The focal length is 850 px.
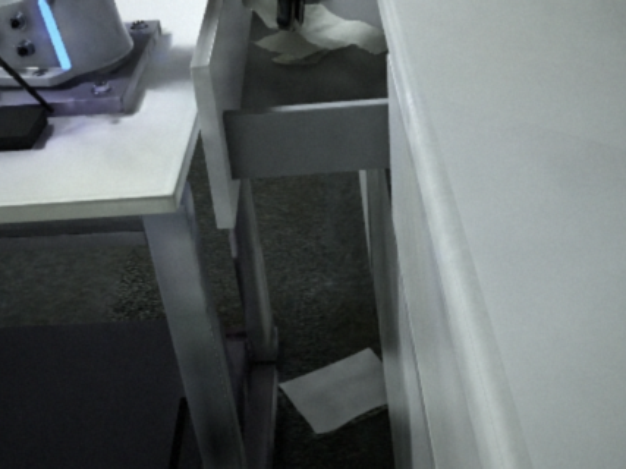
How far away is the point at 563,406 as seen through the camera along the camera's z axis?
302 mm

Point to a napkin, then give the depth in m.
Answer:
(356,390), 1.572 m

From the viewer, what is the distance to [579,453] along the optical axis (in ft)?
0.931

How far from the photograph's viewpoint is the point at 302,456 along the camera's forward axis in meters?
1.459

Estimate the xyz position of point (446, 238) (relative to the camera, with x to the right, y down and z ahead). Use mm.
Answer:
(63, 2, 399)

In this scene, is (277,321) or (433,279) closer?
(433,279)

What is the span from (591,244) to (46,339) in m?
1.204

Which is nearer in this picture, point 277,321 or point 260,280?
point 260,280

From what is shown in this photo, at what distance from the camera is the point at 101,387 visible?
1.325 metres

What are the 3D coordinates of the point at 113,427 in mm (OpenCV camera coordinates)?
(-292, 282, 1255)

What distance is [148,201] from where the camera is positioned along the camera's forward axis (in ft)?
2.447

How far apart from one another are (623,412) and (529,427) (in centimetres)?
3.4

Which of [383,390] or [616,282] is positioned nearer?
[616,282]

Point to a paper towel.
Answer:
[355, 34]

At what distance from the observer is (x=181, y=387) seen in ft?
4.308

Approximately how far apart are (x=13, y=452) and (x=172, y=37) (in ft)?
2.066

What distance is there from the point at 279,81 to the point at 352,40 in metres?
0.128

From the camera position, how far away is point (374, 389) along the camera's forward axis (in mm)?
1568

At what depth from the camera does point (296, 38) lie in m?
1.130
